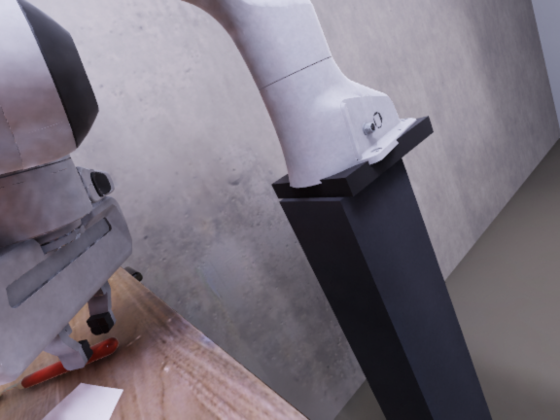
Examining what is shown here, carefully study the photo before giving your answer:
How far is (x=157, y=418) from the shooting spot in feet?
0.755

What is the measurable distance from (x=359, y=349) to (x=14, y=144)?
0.589 meters

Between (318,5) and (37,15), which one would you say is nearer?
(37,15)

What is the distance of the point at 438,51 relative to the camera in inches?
58.31

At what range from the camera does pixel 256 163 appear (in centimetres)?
102.0

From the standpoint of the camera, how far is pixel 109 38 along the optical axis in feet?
2.725

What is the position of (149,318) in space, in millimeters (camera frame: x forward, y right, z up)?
(375, -133, -112)

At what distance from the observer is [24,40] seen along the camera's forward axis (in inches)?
7.14

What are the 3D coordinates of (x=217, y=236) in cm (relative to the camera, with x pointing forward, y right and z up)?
(95.9, -16.4, -7.1)

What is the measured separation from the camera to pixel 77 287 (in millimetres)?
311

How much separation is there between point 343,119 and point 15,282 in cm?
35.8

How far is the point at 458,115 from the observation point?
155.7 cm

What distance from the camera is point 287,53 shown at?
425 mm

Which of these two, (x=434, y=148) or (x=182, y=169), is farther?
(x=434, y=148)

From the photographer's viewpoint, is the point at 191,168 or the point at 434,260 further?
the point at 191,168

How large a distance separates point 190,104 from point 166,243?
1.172 feet

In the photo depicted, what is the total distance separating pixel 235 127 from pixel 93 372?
761mm
